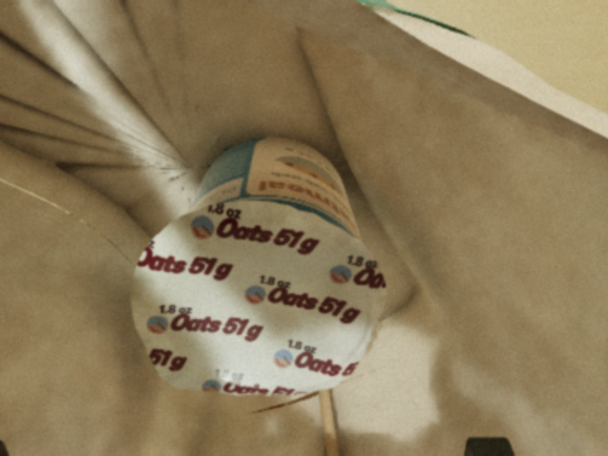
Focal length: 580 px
What depth does the camera see the cup at x=252, y=235 at?
The distance between the lens and the cup at x=252, y=235 is 0.201 meters.

What depth does the camera see the spot at pixel x=573, y=344 at?
The distance between the lens and the spot at pixel x=573, y=344 is 0.132 meters.

What depth does the camera see the spot at pixel x=110, y=232 at?
The distance between the lens and the spot at pixel x=110, y=232 is 0.268 meters.

